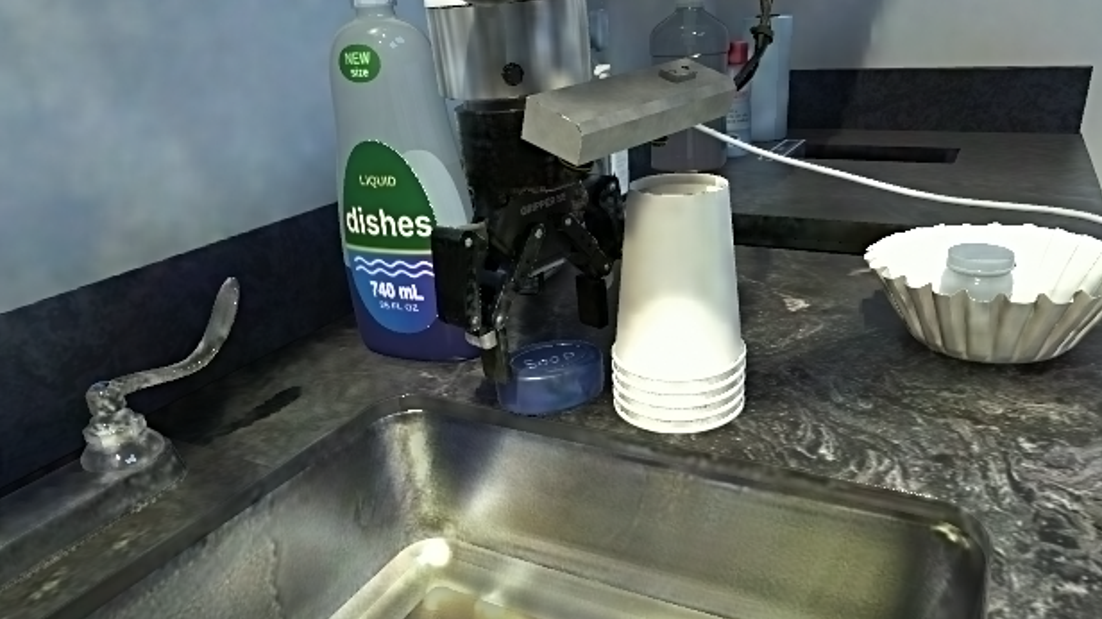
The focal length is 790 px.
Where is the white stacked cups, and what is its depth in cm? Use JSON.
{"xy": [682, 242], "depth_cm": 44.5}
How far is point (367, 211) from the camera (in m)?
0.56
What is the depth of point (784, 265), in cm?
76.7
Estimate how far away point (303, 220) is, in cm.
64.5
